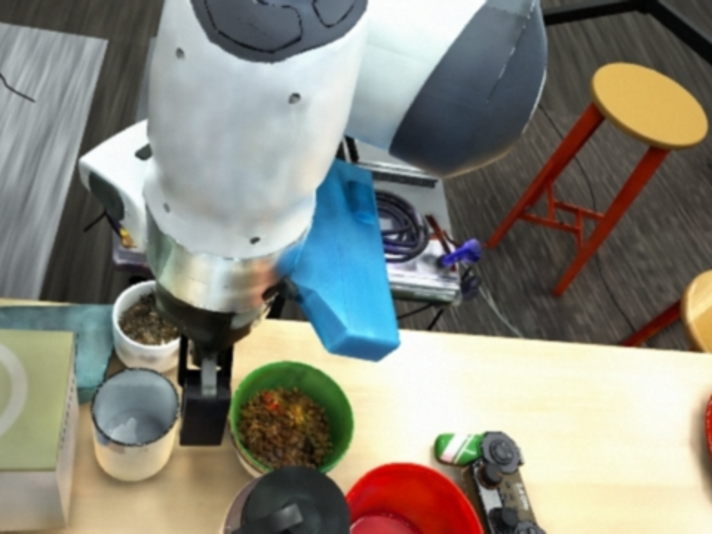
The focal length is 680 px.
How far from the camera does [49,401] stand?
49.5cm

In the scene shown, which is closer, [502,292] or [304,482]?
[304,482]

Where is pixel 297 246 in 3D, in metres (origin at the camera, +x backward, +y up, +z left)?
(-0.344, 0.010, 0.030)

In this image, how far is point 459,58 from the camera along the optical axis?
1.036 ft

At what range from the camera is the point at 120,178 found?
351 millimetres

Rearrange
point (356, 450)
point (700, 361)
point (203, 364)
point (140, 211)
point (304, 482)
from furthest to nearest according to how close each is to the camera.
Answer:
point (700, 361), point (356, 450), point (304, 482), point (203, 364), point (140, 211)

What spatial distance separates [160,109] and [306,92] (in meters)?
0.062

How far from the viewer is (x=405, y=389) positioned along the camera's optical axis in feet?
2.510

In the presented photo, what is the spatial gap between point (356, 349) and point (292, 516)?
0.134m

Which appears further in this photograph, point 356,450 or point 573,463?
point 573,463

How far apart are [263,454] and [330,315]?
310 millimetres

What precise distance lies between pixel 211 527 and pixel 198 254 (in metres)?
0.393

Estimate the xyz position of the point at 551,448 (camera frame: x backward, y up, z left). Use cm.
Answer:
(-77.0, -20.5, -21.9)

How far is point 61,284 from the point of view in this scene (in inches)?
72.42

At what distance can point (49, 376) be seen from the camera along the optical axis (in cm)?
50.7

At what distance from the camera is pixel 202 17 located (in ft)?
0.772

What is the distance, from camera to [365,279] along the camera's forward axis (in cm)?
39.6
